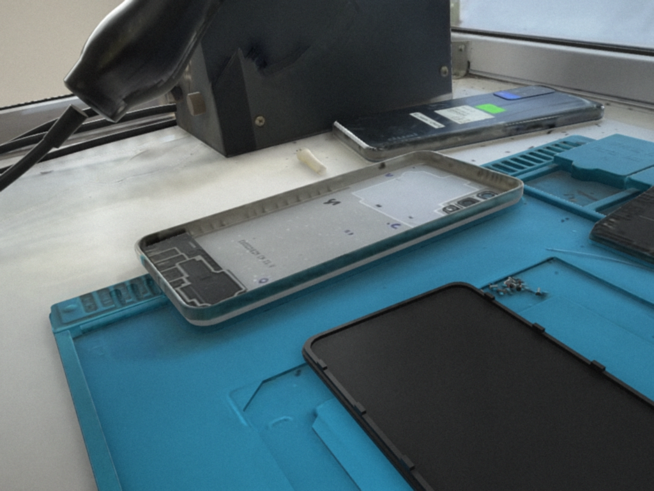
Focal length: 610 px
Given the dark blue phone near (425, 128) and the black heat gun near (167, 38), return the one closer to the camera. The black heat gun
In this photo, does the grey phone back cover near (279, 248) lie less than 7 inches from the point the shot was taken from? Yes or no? No
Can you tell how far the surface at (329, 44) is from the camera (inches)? 15.6 inches
